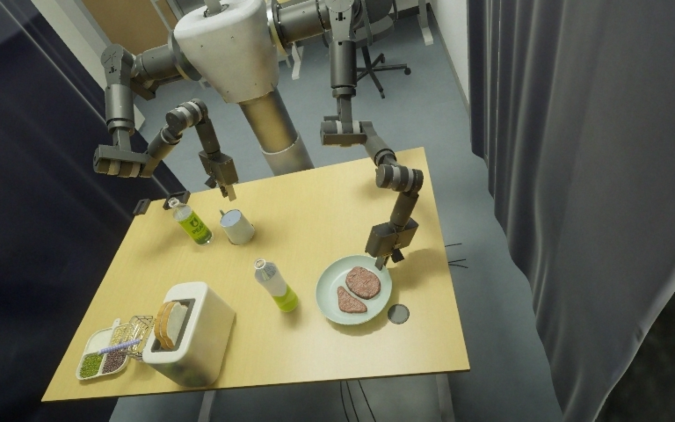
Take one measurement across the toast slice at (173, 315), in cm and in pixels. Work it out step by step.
Real size: about 9.5 cm
Opposite edges: (165, 340), (179, 302)
Size in the image = sqrt((179 - 165)^2 + (340 - 302)^2) = 40 px
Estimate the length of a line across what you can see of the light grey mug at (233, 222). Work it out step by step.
Real size: about 12.4 cm
Opposite edges: (226, 212), (247, 241)
Size in the image = sqrt((247 - 226)^2 + (241 - 212)^2) = 36 px
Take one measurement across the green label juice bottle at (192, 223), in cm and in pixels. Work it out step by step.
Real size: about 21.4 cm
Opposite edges: (170, 198), (209, 243)
Size in the image = sqrt((209 - 170)^2 + (243 - 198)^2) = 60 px
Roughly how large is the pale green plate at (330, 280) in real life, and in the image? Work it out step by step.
Real size: about 21.3 cm
Opposite edges: (315, 289), (391, 289)
Size in the image = 391 - 315 = 76 px
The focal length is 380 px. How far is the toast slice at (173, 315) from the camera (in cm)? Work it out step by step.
Depth = focal length * real size / size in the image = 380 * 9.5 / 40 = 90.2 cm
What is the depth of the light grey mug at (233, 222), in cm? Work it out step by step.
Depth = focal length * real size / size in the image = 380 * 12.4 / 36 = 130.9 cm
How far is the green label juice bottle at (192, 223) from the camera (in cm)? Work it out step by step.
Depth = focal length * real size / size in the image = 380 * 21.4 / 60 = 135.5 cm
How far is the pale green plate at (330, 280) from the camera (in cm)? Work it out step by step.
Depth = focal length * real size / size in the image = 380 * 21.3 / 76 = 106.5 cm
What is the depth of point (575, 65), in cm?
85.0
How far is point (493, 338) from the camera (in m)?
1.62
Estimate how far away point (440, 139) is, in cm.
255.9
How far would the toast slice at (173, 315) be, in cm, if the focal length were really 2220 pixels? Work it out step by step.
Depth = focal length * real size / size in the image = 2220 * 9.5 / 40 = 527.2 cm
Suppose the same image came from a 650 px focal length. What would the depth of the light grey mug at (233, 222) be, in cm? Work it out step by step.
Depth = focal length * real size / size in the image = 650 * 12.4 / 36 = 223.9 cm
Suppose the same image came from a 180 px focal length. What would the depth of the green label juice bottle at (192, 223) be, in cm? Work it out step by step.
Depth = focal length * real size / size in the image = 180 * 21.4 / 60 = 64.2 cm
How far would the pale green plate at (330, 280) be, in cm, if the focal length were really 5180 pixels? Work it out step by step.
Depth = focal length * real size / size in the image = 5180 * 21.3 / 76 = 1451.8 cm
